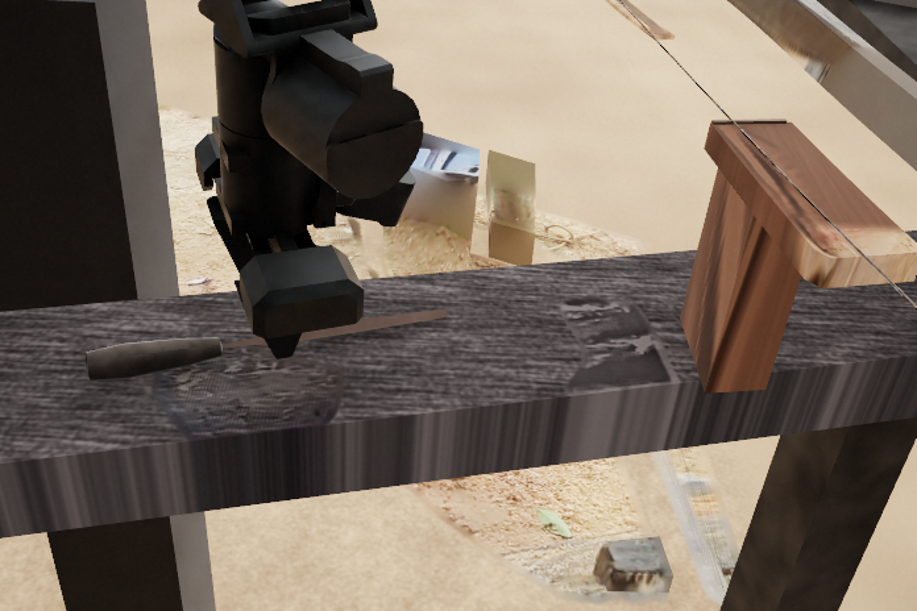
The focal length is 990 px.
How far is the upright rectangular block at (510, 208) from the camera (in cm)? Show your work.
True size ≈ 12.0 cm
Edge pixels: (487, 208), (536, 208)
Size in pixels = 536 - 487 = 49 px
Depth = focal length · true size / size in pixels = 990 · 12.0 / 49 = 242.4 cm
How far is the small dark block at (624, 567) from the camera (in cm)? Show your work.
True size ≈ 10.8 cm
Edge pixels: (599, 570), (669, 563)
Size in pixels = √((669 - 599)² + (570 - 563)²) = 70 px
Depth = focal length · true size / size in pixels = 990 · 10.8 / 70 = 152.7 cm
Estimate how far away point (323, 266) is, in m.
0.54
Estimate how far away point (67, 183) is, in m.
0.84
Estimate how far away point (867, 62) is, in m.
0.67
